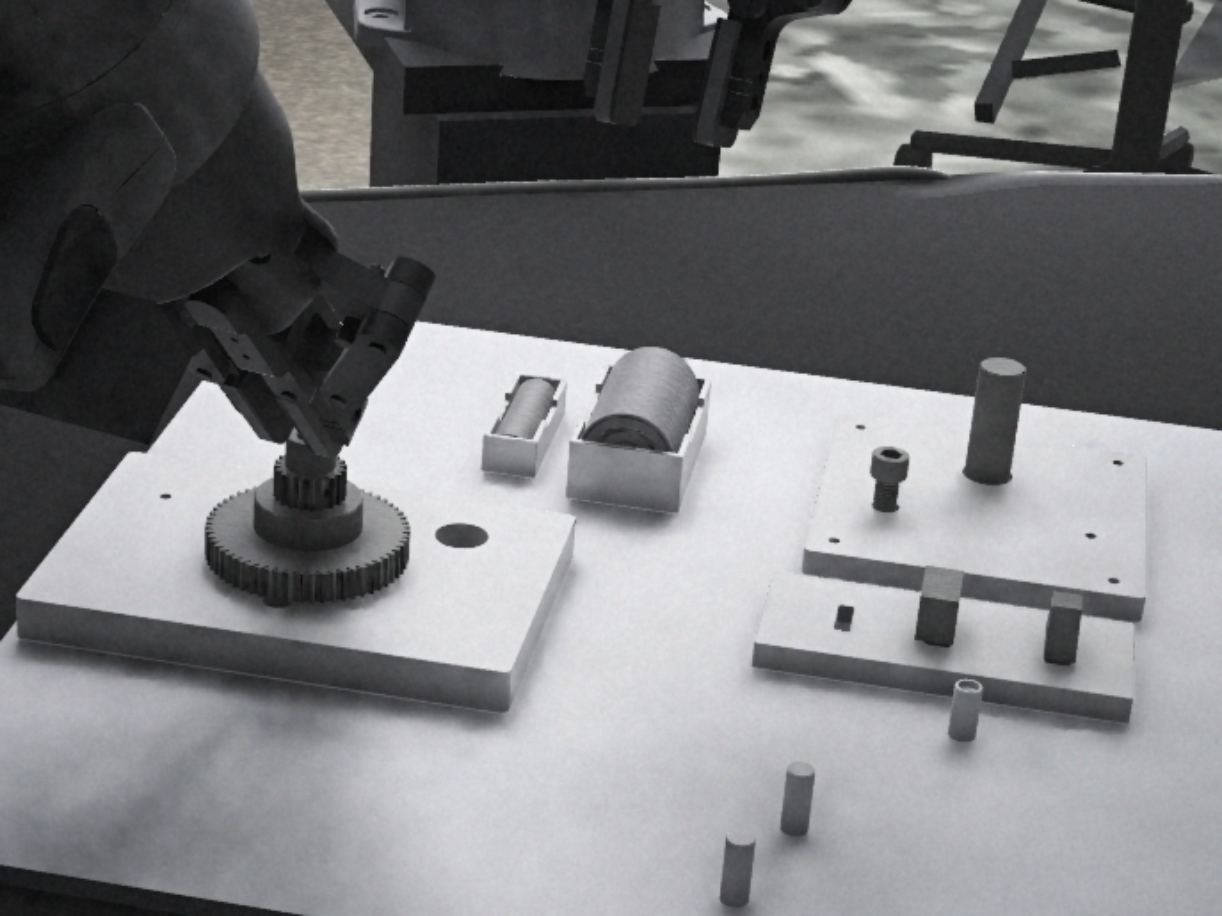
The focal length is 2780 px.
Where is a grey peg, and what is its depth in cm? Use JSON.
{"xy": [996, 431], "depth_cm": 93.5}
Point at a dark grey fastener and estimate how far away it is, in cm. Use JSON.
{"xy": [888, 479], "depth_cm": 91.3}
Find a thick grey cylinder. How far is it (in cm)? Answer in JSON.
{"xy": [646, 383], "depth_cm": 94.2}
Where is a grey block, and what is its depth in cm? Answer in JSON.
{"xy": [940, 616], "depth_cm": 83.6}
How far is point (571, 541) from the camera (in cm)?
88.9
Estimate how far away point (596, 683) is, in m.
0.825
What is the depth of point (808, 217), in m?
1.204
